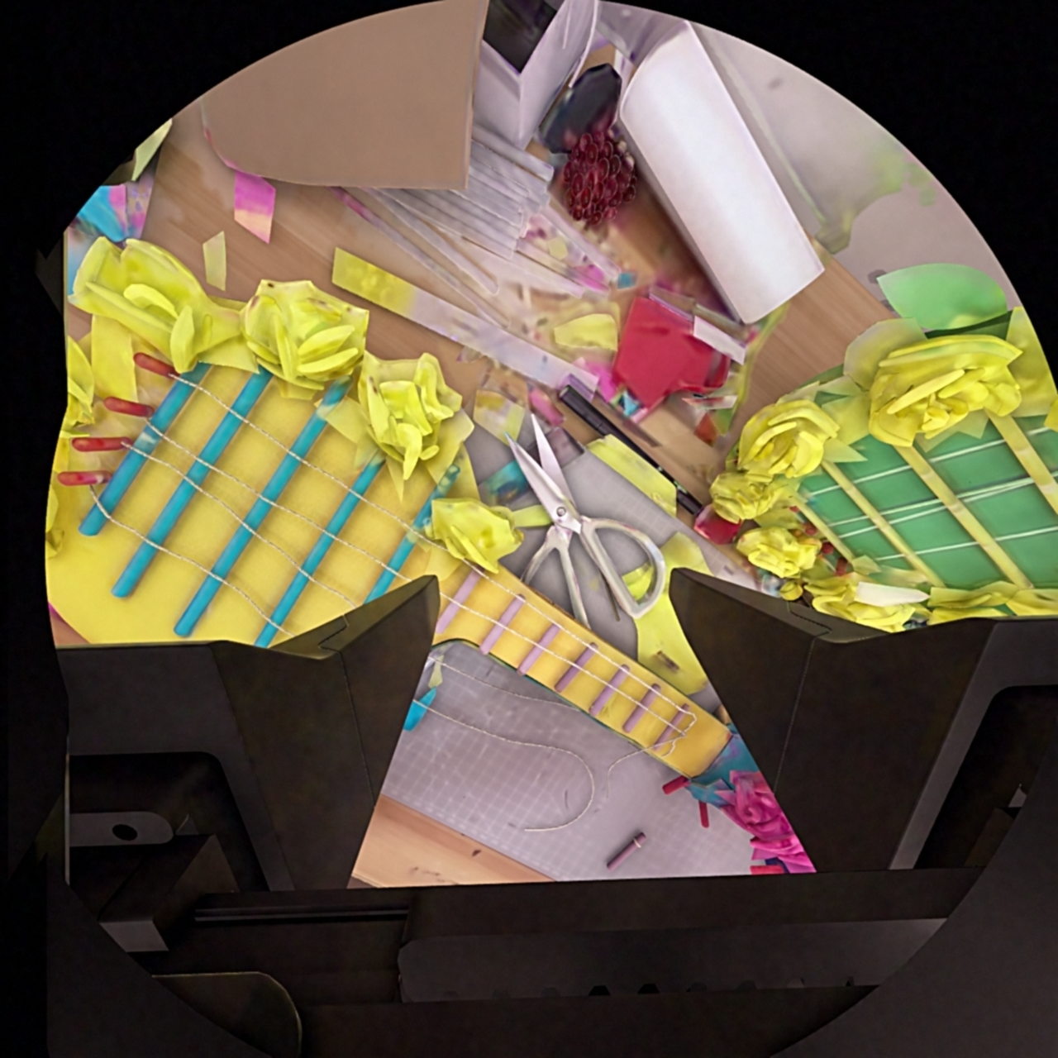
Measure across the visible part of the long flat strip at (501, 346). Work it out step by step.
Physical size: about 18.9 cm
Edge pixels: (334, 265), (594, 392)
Apparent size = sqrt((594 - 334)^2 + (392 - 265)^2) = 289 px
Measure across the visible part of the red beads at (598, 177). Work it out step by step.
Physical size: about 4.9 cm
Edge pixels: (563, 180), (634, 174)
Apparent size = sqrt((634 - 563)^2 + (180 - 174)^2) = 71 px
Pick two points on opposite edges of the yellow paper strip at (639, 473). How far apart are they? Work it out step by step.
Physical size: about 7.6 cm
Edge pixels: (597, 439), (676, 502)
Apparent size = sqrt((676 - 597)^2 + (502 - 439)^2) = 101 px
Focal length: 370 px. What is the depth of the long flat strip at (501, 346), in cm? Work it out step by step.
Depth = focal length * physical size / apparent size = 370 * 18.9 / 289 = 24.2 cm
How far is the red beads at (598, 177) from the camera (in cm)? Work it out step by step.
Depth = focal length * physical size / apparent size = 370 * 4.9 / 71 = 25.5 cm
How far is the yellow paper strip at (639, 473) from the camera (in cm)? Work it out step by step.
Depth = focal length * physical size / apparent size = 370 * 7.6 / 101 = 27.8 cm
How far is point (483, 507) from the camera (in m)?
0.211
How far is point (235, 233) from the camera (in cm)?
23.6
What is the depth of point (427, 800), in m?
0.285
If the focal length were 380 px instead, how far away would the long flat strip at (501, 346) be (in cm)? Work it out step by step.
Depth = focal length * physical size / apparent size = 380 * 18.9 / 289 = 24.9 cm
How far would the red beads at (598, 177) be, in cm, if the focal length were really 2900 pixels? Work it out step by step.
Depth = focal length * physical size / apparent size = 2900 * 4.9 / 71 = 200.1 cm
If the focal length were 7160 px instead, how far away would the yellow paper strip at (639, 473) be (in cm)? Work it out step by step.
Depth = focal length * physical size / apparent size = 7160 * 7.6 / 101 = 538.8 cm
